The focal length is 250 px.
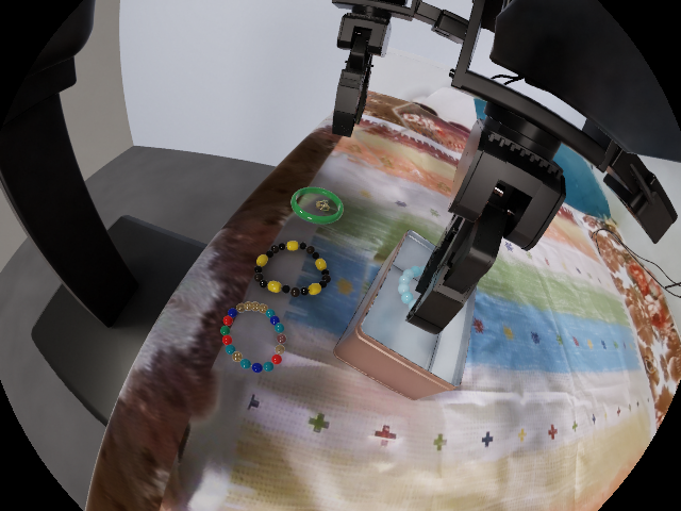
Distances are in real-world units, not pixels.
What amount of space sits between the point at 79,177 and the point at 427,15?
58.3 centimetres

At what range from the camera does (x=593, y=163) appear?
76mm

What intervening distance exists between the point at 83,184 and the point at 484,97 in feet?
1.864

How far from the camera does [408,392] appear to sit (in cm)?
20.8

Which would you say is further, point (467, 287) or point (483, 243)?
point (467, 287)

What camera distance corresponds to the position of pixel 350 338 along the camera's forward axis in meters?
0.194

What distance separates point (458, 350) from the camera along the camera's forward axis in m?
0.212

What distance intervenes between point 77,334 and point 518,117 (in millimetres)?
842

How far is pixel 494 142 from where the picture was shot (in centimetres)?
9.6

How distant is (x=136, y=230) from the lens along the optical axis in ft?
2.004

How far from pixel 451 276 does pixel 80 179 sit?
1.847ft

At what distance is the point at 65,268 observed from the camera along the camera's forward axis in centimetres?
25.8

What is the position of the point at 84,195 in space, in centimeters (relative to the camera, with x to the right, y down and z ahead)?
(-47.0, -11.0, 27.5)

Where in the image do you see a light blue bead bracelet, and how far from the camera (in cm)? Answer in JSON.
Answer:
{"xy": [401, 289], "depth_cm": 24.3}

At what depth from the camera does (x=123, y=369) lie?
355mm

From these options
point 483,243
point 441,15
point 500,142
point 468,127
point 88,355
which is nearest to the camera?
point 500,142

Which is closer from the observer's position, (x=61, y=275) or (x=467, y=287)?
(x=467, y=287)

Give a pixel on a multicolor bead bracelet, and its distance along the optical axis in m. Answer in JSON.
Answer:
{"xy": [261, 308], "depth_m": 0.225}

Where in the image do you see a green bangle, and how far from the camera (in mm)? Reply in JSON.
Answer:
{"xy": [301, 215], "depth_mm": 329}

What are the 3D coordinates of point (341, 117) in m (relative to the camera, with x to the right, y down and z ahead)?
(0.001, -0.167, 0.271)
